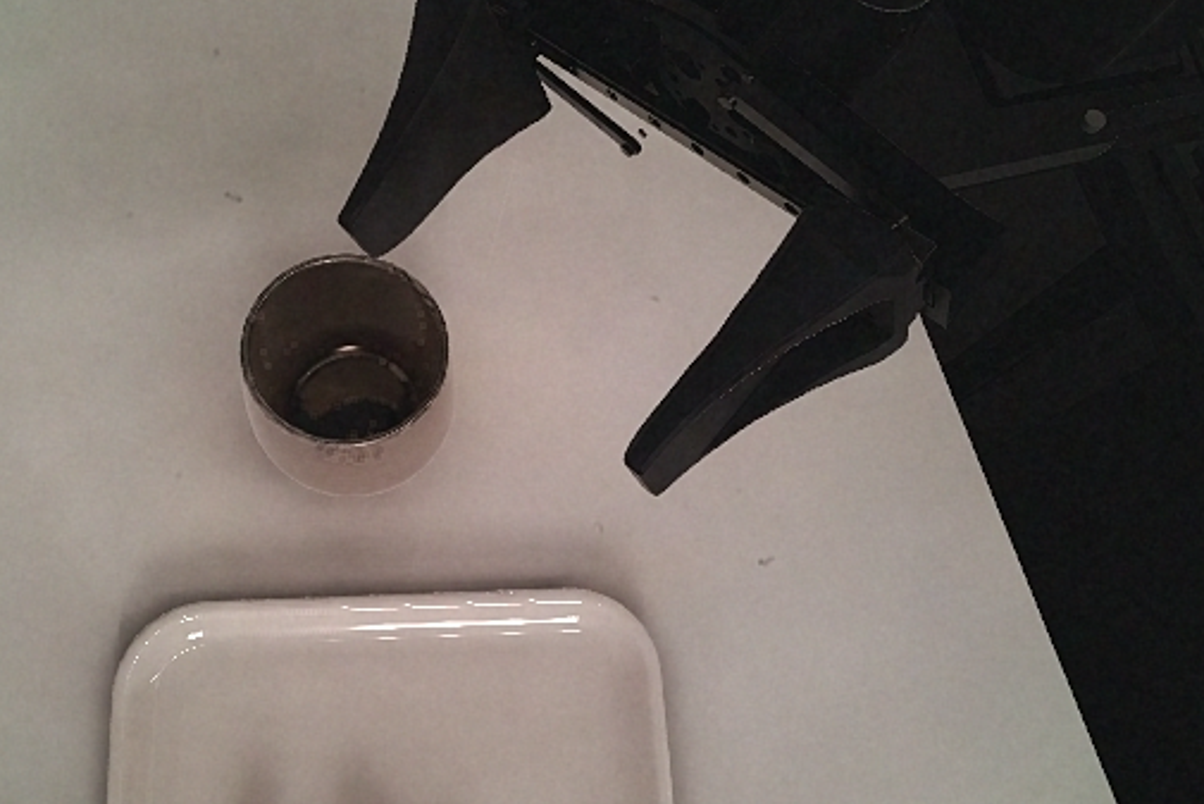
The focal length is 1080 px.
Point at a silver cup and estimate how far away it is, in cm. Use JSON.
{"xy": [365, 332], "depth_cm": 41.4}
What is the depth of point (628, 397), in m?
0.43
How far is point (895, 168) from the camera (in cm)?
24.0
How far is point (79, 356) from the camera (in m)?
0.42
